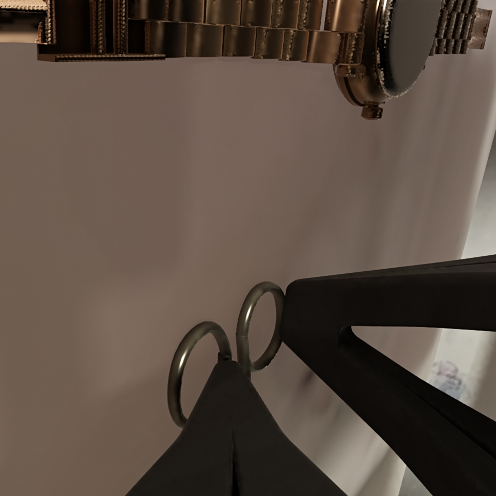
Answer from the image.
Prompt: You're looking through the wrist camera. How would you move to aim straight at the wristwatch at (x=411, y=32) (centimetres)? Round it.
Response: right by 4; up by 6

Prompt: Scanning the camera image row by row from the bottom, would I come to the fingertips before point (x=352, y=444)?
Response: no

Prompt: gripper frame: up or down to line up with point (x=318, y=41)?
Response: up

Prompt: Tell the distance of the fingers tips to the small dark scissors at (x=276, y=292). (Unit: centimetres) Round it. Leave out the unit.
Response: 2

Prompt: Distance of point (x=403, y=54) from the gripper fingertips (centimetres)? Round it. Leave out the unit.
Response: 8

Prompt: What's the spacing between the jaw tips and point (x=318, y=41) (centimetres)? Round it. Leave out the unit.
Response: 7

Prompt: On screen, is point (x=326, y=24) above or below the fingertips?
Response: above

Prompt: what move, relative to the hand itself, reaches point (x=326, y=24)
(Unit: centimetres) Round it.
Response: right by 2; up by 7; forward by 3

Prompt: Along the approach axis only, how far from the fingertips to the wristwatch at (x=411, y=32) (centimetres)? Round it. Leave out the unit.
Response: 4

